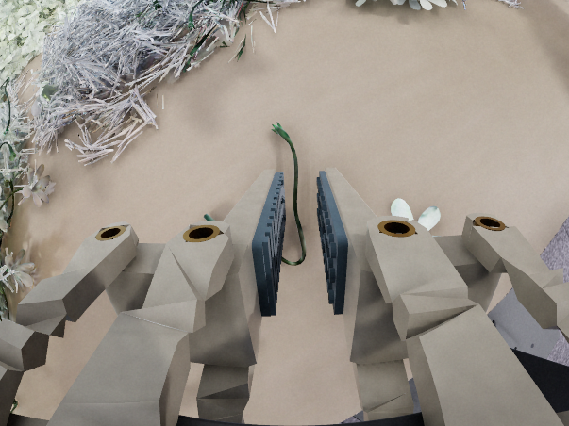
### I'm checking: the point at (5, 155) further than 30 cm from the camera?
No

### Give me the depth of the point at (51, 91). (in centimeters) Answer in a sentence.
The distance between the lens and the point at (51, 91) is 13.8 cm.

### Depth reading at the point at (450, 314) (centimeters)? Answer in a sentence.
The camera is separated from the point at (450, 314) by 2.3 cm.

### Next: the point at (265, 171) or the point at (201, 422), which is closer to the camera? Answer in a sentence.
Of the point at (265, 171) and the point at (201, 422), the lower depth value goes to the point at (201, 422).

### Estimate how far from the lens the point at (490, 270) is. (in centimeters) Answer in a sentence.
Looking through the camera, the point at (490, 270) is about 3.2 cm away.

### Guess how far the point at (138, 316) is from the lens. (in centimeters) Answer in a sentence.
From where the picture was taken, the point at (138, 316) is about 2.5 cm away.

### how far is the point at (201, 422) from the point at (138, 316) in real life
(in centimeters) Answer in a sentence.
A straight line from the point at (138, 316) to the point at (201, 422) would be 1.3 cm long.

